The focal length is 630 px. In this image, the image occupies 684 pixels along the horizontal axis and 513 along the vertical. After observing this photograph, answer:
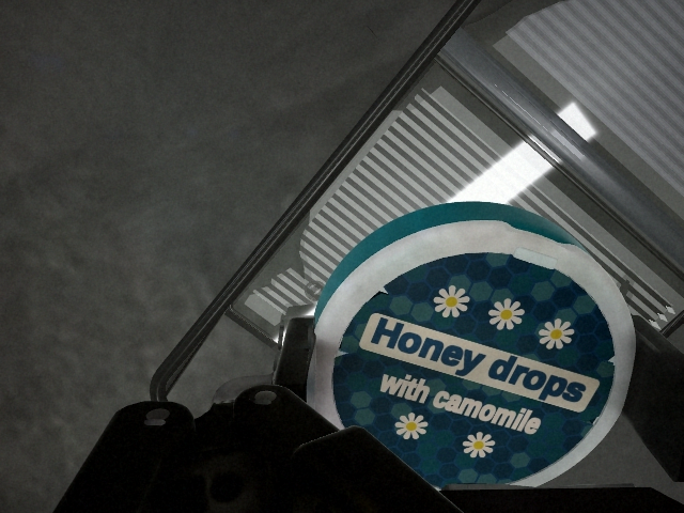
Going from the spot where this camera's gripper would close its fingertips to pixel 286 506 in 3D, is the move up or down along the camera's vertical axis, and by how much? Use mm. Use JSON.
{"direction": "down", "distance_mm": 25}

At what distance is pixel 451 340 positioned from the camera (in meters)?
0.15

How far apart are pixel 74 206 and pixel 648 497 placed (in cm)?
17.0

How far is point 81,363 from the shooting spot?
215 millimetres

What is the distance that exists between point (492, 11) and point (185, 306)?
0.420ft

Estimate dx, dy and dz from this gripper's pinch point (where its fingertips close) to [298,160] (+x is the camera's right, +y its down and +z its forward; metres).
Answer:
(-0.044, -0.051, 0.016)

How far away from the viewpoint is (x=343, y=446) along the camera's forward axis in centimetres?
9.4

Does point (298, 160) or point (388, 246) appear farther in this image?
point (298, 160)

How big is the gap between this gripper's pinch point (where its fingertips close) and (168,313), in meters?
0.10

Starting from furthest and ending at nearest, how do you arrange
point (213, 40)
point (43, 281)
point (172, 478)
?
point (43, 281), point (213, 40), point (172, 478)

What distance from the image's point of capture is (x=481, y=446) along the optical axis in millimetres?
158

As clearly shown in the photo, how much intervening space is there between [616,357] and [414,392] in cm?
4.8

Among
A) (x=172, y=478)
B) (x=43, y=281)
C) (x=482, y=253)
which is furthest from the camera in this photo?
(x=43, y=281)

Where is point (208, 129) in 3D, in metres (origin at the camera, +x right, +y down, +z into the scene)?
(-0.039, -0.037, 0.186)

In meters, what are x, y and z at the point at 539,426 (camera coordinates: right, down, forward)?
(0.048, 0.042, 0.156)

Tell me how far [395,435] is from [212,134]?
0.10 meters

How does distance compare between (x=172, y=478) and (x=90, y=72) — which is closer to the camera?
(x=172, y=478)

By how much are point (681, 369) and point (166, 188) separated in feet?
0.48

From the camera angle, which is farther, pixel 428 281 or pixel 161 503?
pixel 428 281

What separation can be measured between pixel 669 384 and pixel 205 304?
134 millimetres

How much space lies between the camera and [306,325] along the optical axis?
15.2cm

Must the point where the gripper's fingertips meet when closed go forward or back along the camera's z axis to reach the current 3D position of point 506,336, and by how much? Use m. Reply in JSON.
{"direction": "back", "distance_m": 0.026}

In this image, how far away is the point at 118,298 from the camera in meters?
0.21

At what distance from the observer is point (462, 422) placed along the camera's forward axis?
0.510ft

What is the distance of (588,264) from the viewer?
0.14 metres

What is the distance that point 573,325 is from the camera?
145mm

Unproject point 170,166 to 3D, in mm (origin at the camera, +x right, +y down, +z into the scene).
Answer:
(-52, -27, 190)
